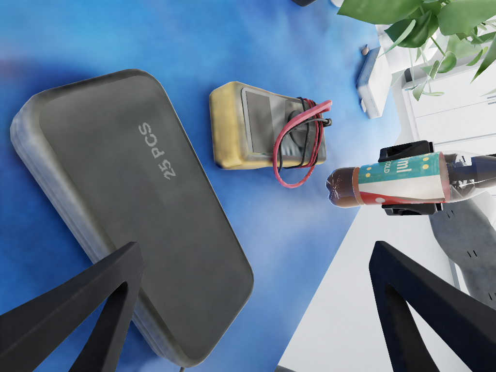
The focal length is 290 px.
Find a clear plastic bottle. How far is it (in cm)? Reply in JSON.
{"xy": [463, 168], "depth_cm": 32.6}
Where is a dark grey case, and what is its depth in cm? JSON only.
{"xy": [106, 174], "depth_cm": 17.8}
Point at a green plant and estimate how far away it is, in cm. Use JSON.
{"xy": [450, 16], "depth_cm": 42.7}
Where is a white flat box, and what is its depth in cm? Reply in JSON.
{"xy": [377, 85], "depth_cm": 64.5}
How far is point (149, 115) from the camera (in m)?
0.204
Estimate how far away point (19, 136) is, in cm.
15.9
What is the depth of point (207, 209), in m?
0.233
